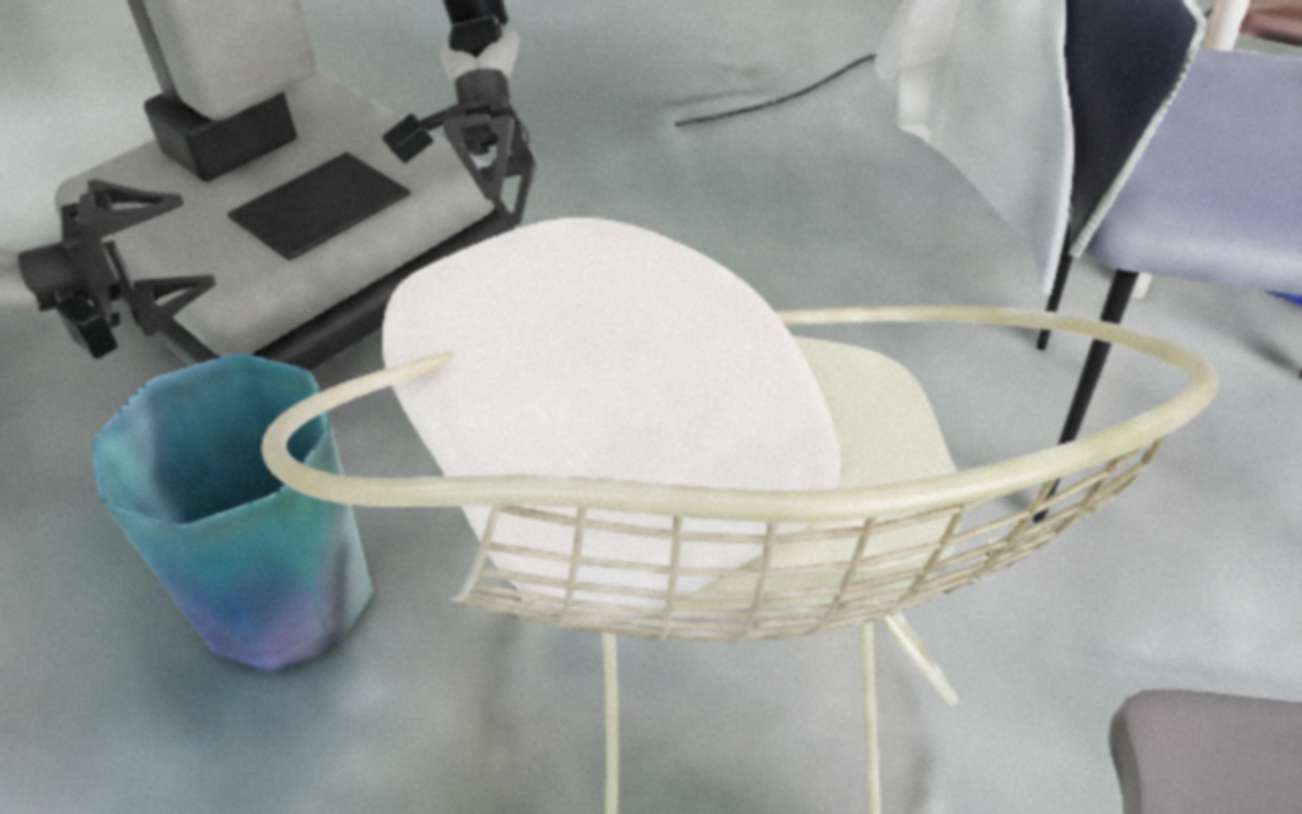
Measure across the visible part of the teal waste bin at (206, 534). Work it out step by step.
Physical span ≈ 34.5 cm
Opposite edges: (187, 366), (273, 671)
Span in pixels = √((273 − 187)² + (671 − 366)²) = 317 px
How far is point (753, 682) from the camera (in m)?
1.214
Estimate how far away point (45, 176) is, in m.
1.971
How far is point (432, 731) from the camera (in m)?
1.187
